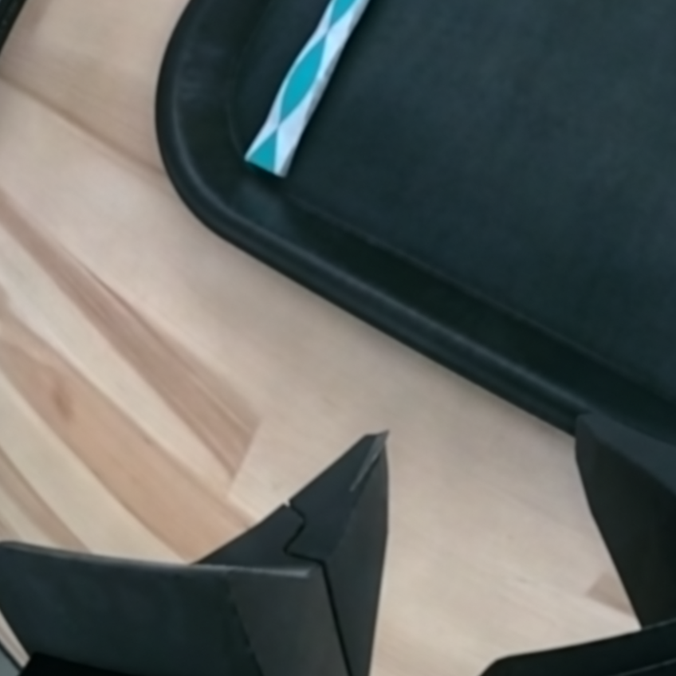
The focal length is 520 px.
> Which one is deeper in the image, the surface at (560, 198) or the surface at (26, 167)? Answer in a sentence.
That's the surface at (26, 167).
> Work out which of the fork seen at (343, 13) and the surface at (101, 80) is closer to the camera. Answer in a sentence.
The fork seen at (343, 13) is the nearer one.
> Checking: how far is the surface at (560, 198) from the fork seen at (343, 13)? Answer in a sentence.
That's roughly 9.5 cm.
